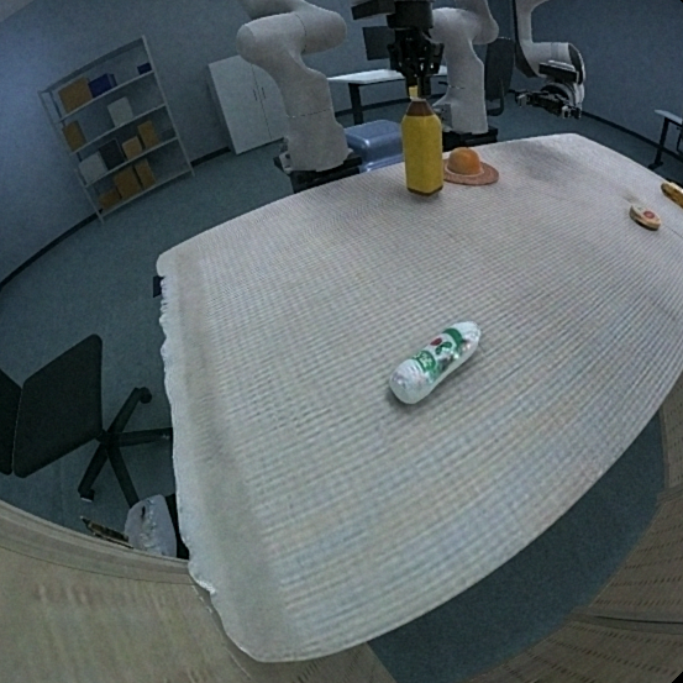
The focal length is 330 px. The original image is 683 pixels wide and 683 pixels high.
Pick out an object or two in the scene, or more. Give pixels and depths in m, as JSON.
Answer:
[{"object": "brown woven coaster", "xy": [492, 178], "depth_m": 0.611}, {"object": "drink bottle", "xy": [426, 150], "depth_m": 0.493}, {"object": "orange jelly cup", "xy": [460, 162], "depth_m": 0.611}, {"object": "yellow gold snack packet", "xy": [670, 192], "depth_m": 0.525}]

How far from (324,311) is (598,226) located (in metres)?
0.549

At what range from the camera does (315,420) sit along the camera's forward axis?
1.095ft

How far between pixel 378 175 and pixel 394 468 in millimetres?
625

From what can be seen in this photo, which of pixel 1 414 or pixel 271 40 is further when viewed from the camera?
pixel 1 414

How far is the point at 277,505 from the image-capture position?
0.281 meters

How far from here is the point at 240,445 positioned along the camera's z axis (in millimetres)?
326

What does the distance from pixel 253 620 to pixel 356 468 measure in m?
0.174

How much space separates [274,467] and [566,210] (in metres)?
0.673

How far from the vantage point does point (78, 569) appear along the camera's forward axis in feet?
0.418

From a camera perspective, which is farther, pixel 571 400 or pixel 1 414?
pixel 1 414

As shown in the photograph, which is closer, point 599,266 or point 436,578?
point 436,578

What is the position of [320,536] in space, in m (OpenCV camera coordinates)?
(-0.018, 0.172, 0.258)

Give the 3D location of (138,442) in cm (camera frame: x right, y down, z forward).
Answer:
(-76.5, 38.7, 106.1)

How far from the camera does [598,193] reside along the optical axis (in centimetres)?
56.1

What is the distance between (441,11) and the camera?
0.517m

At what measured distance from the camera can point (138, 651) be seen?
0.120 meters

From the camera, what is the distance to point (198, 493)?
295 mm
